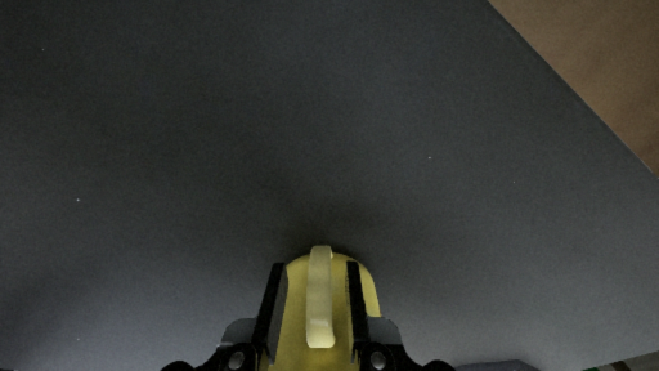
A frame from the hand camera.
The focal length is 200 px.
Input: I want to know the distance between the gripper fingertips and point 206,89. Tell me briefly.
Output: Estimated at 0.112 meters.
Input: Does the end effector have to travel left to line up with point 255,22?
Output: yep
Input: How far off is point 332,262 from the hand's fingertips? Tell me briefly.
Output: 0.044 meters in a straight line.
